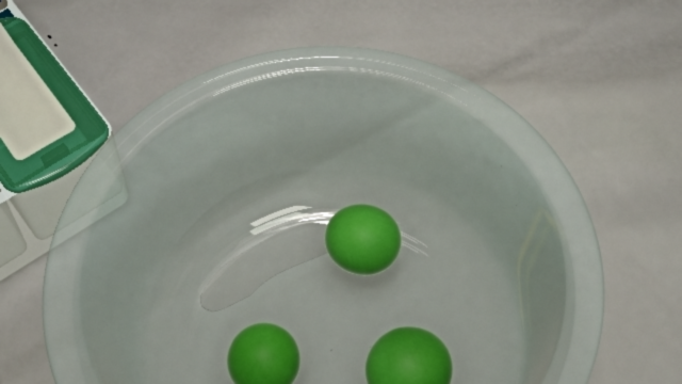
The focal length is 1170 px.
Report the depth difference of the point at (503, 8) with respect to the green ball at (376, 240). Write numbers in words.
fifty-eight millimetres
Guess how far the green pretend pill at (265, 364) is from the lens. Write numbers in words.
two hundred thirty-eight millimetres
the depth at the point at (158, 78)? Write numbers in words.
three hundred one millimetres
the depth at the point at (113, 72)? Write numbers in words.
three hundred two millimetres
